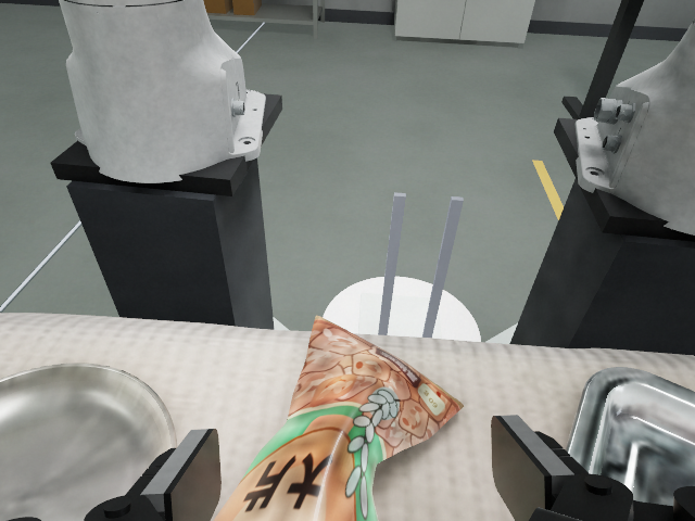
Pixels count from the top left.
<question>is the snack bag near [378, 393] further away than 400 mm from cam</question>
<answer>no</answer>
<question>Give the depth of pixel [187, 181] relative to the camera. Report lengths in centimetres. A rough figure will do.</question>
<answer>Around 43 cm.</answer>
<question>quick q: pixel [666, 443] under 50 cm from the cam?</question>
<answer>yes</answer>
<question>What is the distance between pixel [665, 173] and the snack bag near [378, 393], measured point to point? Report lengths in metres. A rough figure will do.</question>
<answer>roughly 0.32 m</answer>
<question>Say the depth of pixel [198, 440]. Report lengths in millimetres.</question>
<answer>It's about 128 mm away.</answer>
